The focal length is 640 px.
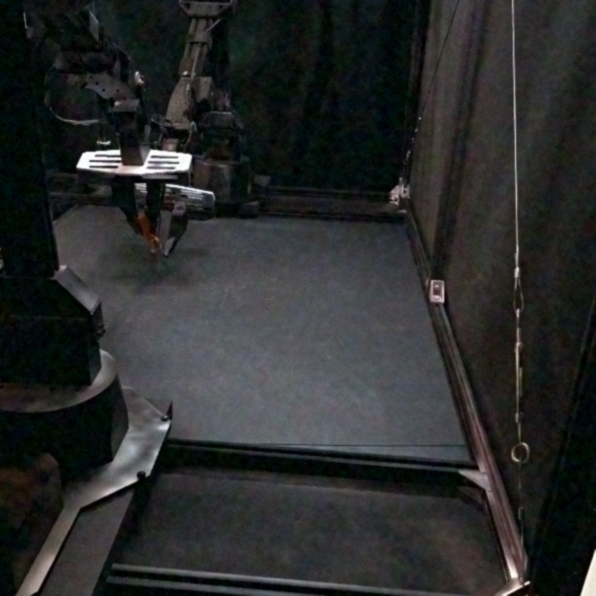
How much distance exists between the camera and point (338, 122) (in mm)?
1525

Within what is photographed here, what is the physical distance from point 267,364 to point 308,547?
31.6cm

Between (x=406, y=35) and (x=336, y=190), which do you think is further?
(x=336, y=190)

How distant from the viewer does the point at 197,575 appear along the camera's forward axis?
0.512 meters

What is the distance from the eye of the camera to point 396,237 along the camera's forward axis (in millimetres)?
1343

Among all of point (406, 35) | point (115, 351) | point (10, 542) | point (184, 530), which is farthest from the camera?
point (406, 35)

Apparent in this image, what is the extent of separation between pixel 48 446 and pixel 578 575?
1.419 feet

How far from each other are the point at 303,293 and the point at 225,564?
57.2 centimetres

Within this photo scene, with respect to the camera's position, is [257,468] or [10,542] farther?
[257,468]

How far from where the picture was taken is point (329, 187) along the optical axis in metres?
1.605

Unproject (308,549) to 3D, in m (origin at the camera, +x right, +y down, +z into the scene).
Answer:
(0.010, 0.225, 0.566)

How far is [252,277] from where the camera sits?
111.5 centimetres

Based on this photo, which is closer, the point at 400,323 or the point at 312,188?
the point at 400,323

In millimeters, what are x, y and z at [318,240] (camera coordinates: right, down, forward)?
(43, -118, 1306)

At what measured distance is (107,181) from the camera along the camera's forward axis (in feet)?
2.841

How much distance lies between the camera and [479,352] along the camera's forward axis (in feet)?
2.550

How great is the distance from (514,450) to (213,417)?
1.144 ft

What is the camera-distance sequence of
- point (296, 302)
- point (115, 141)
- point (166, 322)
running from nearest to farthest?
point (166, 322)
point (296, 302)
point (115, 141)

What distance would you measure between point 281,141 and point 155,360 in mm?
882

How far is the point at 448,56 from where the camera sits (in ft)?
3.722

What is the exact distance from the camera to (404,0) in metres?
1.414

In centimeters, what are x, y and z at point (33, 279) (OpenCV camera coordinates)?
(-22.3, -1.5, 53.5)

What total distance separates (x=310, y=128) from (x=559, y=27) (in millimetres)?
1010
